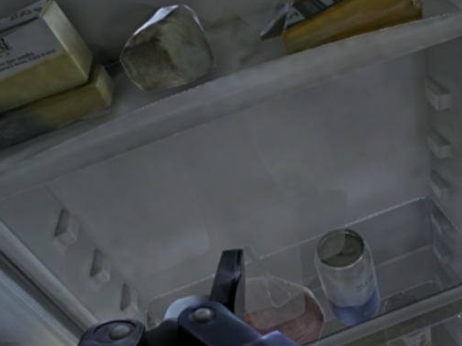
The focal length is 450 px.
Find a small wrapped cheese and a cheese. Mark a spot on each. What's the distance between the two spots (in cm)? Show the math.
Small wrapped cheese: pixel (161, 58), depth ≈ 28.7 cm
Cheese: pixel (58, 106), depth ≈ 28.9 cm
Offset across the image ≈ 7.3 cm
Depth offset = 28.9 - 28.7 = 0.2 cm
Total distance = sqrt(offset across the image^2 + depth offset^2) = sqrt(7.3^2 + 0.2^2) = 7.3 cm
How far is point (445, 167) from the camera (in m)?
0.49
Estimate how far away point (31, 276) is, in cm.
37.1
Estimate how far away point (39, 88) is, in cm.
28.7
